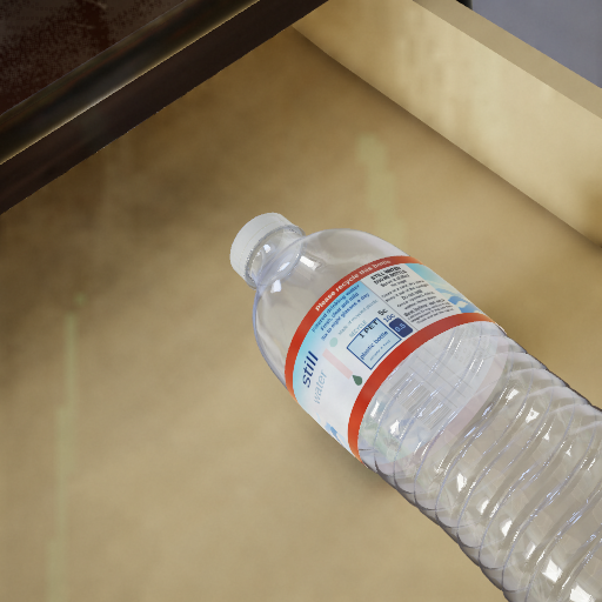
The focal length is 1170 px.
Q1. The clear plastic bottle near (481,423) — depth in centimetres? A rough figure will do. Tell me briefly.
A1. It's about 34 centimetres away.

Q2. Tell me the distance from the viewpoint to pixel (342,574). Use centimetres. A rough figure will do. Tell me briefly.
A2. About 39 centimetres.

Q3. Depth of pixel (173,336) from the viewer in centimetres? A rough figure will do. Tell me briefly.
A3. It's about 46 centimetres away.

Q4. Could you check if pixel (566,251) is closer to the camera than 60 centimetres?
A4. Yes

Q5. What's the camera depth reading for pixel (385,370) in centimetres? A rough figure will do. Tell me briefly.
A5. 36 centimetres, roughly.

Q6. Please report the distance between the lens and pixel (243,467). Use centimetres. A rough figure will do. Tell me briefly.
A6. 42 centimetres, roughly.

